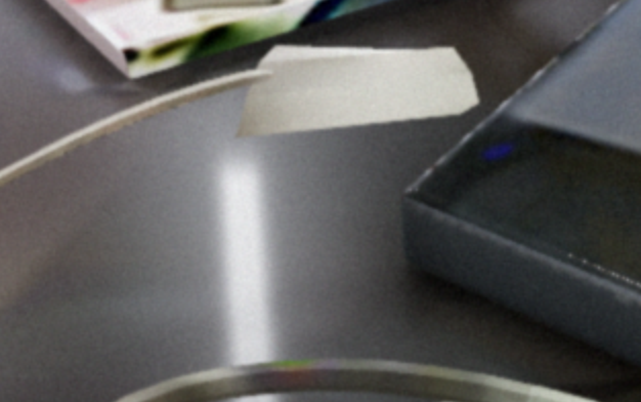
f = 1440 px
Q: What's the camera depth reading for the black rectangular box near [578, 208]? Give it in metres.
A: 0.246 m
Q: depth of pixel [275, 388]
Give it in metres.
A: 0.210 m
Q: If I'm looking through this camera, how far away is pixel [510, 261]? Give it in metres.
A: 0.241 m
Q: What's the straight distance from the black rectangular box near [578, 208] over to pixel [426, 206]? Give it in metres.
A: 0.026 m
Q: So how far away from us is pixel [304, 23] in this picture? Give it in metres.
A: 0.345 m
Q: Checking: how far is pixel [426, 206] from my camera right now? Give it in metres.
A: 0.251 m
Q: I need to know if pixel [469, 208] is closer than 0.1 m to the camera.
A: no
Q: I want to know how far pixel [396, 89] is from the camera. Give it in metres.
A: 0.249 m
